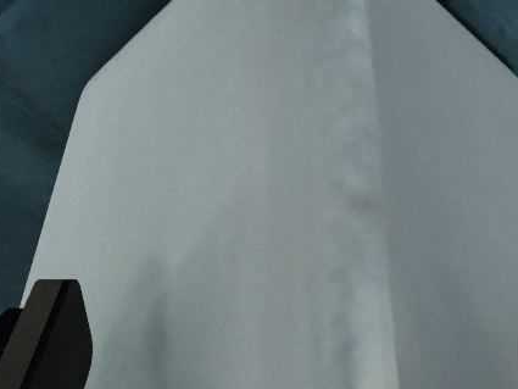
Sideways, where's the spot at [101, 215] compared to the fingertips (m)?
left by 0.054 m
The spot at [199, 29] sideways from the fingers: how far (m)?
left by 0.029 m
Robot, how far forward along the approach axis is the spot at [101, 215] from your fingertips (m)?
0.049 m
